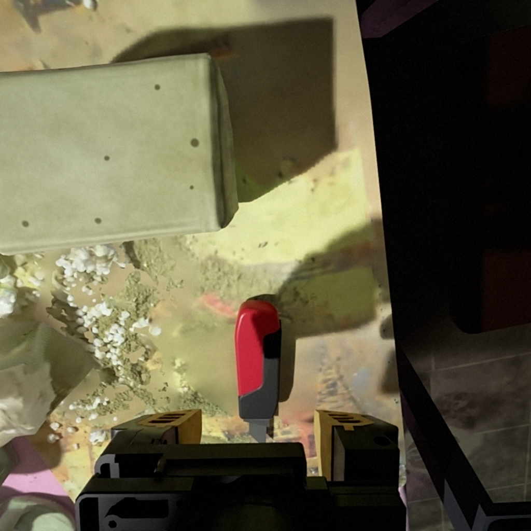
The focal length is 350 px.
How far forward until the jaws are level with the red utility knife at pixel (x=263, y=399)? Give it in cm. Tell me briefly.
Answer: 5.8 centimetres from the fingertips.
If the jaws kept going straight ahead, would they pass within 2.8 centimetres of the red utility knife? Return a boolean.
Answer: true
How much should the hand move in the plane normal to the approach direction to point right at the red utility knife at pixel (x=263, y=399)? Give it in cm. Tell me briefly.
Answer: Shift 0.3 centimetres to the right and 1.3 centimetres down.
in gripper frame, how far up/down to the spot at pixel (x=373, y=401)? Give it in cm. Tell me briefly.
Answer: Go 2.6 centimetres down.
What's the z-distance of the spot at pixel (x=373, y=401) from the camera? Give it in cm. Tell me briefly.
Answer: 28.6 centimetres from the camera.
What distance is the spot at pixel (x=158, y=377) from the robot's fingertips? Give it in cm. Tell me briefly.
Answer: Distance is 10.6 centimetres.
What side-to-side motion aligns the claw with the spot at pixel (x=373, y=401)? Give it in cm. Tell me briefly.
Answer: Just about 9.2 centimetres to the right.
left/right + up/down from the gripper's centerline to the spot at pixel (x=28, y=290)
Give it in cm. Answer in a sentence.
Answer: The offset is 15.9 centimetres to the left and 7.0 centimetres up.
